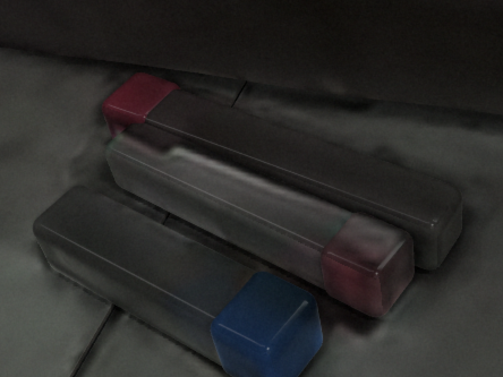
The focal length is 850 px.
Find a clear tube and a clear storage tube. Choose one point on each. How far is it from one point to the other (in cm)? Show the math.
Clear tube: at (380, 263), depth ≈ 16.2 cm
Clear storage tube: at (135, 248), depth ≈ 16.9 cm
Difference across the image ≈ 4.8 cm
Depth difference = 16.9 - 16.2 = 0.7 cm
Straight-line distance = √(difference across the image² + depth difference²) = √(4.8² + 0.7²) = 4.9 cm
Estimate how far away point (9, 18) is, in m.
0.235
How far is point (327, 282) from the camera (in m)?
0.170
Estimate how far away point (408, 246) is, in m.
0.166
